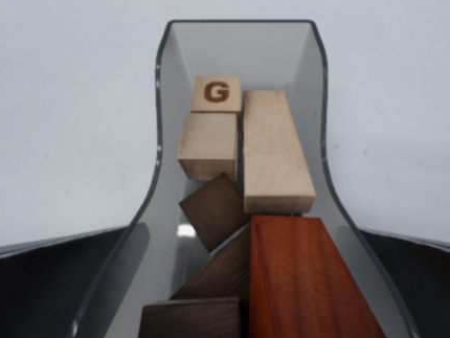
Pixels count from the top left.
What's the long light wooden block at (x=270, y=160)'s width in metres?

A gripper closing on the long light wooden block at (x=270, y=160) needs an opening of about 0.030 meters.

The light wooden cube at (x=215, y=153) is how far from the camera in metres?

The light wooden cube at (x=215, y=153) has a depth from the camera of 0.111 meters.

